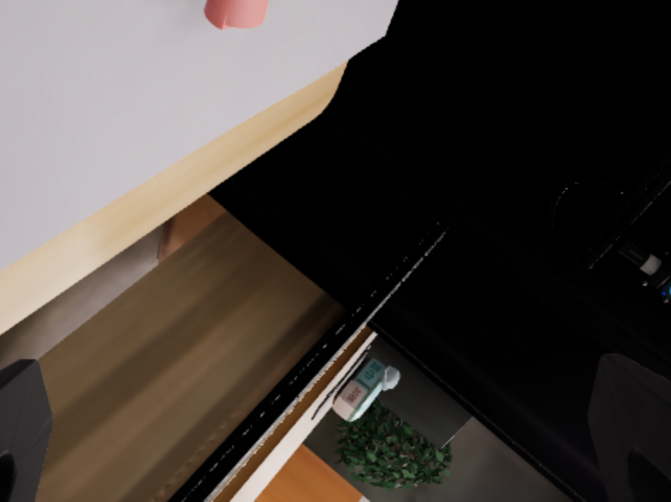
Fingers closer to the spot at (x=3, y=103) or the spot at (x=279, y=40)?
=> The spot at (x=3, y=103)
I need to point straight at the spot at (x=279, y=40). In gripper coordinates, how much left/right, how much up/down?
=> 24 mm left and 49 mm down
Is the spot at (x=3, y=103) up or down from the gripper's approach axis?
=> Down
